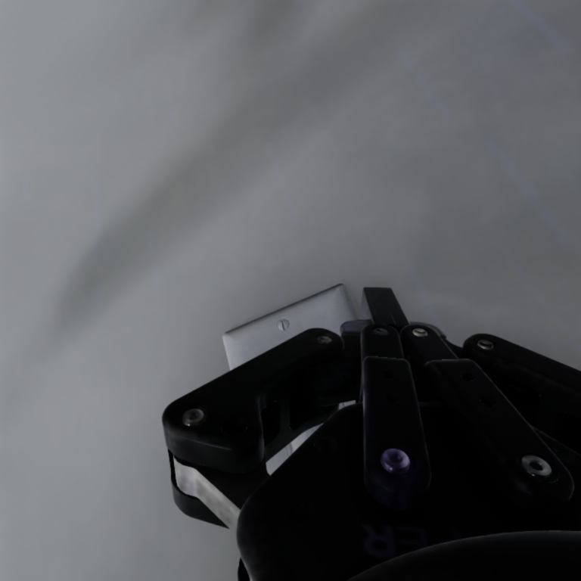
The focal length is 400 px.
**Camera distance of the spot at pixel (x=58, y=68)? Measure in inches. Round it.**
16 inches

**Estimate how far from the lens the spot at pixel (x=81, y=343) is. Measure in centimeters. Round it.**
27 centimeters

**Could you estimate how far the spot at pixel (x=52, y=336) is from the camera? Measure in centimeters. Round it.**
28 centimeters

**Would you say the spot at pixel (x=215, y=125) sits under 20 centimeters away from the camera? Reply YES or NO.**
NO

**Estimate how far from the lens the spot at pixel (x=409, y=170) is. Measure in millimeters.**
233 millimeters

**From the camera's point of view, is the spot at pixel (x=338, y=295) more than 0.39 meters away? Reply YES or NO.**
NO

